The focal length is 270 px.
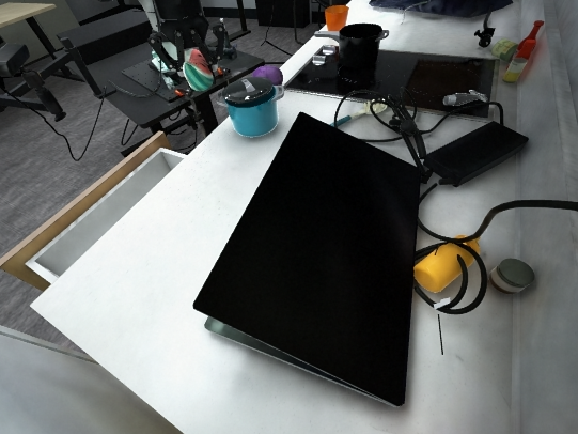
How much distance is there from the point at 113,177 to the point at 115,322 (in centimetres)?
39.9

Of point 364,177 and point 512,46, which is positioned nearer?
point 364,177

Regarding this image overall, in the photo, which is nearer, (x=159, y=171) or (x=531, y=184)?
(x=531, y=184)

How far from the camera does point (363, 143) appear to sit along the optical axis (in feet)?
1.55

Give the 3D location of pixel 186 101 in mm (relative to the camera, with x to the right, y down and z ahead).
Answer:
(-393, -447, 1002)

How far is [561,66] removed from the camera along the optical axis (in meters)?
0.50

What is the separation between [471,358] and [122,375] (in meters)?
0.41

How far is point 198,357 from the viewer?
1.137 ft

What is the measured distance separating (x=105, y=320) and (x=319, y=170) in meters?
0.38

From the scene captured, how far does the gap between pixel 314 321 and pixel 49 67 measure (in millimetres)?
1184

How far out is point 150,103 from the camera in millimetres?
1017

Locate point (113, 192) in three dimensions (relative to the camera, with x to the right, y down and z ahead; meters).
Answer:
(-0.425, -0.061, 0.639)

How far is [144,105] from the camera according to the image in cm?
101.1

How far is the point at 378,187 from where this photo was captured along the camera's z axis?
1.412 feet

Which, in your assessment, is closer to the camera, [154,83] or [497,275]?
[497,275]

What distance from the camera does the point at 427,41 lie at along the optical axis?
83.5 centimetres

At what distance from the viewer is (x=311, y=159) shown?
16.45 inches
